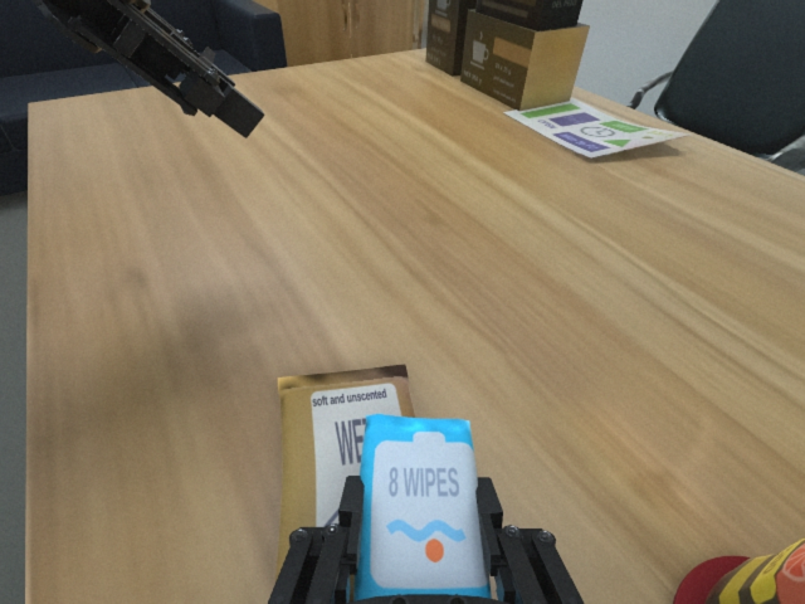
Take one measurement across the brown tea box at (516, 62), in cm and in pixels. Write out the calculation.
True span ≈ 17.6 cm
Endpoints: (462, 55), (577, 70)
Span in the image = √((577 - 462)² + (70 - 55)²) = 116 px
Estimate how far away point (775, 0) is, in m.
1.170
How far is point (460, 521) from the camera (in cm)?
15.4
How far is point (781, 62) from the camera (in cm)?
117.6
